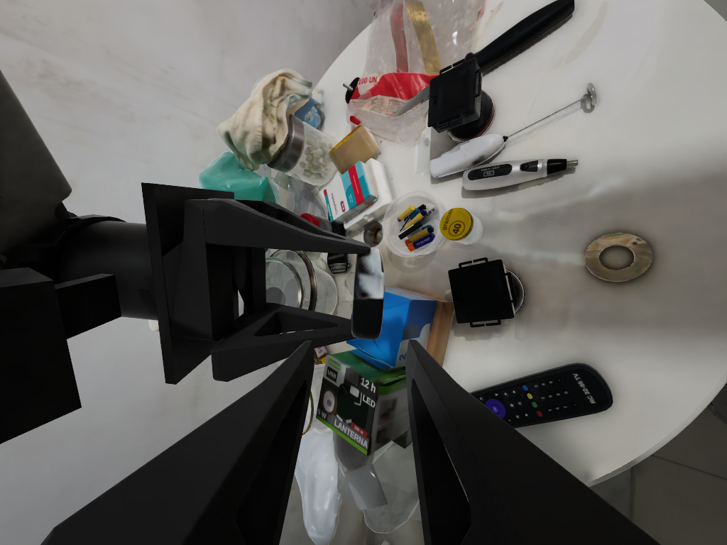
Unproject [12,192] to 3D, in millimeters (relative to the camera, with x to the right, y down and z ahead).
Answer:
(-164, -37, 122)

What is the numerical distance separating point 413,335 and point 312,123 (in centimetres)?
54.9

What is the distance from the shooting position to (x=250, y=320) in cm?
16.4

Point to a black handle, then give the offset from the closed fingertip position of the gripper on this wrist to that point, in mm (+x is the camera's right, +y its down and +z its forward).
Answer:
(508, 46), offset (191, -328, 233)

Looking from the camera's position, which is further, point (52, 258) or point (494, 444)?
point (52, 258)

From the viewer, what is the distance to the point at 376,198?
0.45m

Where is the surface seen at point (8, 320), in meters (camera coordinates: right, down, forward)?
(-0.091, 0.012, 0.067)

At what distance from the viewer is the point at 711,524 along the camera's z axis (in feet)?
2.15

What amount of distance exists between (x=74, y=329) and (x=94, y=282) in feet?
0.06

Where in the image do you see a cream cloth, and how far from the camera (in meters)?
(275, 103), 0.491 meters

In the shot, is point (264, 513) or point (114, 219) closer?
point (264, 513)

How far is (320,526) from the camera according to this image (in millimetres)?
402

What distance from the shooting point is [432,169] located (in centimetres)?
39.3

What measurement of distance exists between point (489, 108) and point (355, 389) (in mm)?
399

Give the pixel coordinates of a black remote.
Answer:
(578, 390)

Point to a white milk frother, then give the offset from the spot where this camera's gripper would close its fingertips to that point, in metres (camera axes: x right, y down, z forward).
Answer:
[466,155], offset (0.143, -0.194, 0.251)

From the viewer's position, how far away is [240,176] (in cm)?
51.5

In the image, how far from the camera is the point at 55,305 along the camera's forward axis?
7.4 cm

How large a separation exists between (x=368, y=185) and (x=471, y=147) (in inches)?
6.48

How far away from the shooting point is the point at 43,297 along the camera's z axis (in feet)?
0.24

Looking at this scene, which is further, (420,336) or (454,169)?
(454,169)
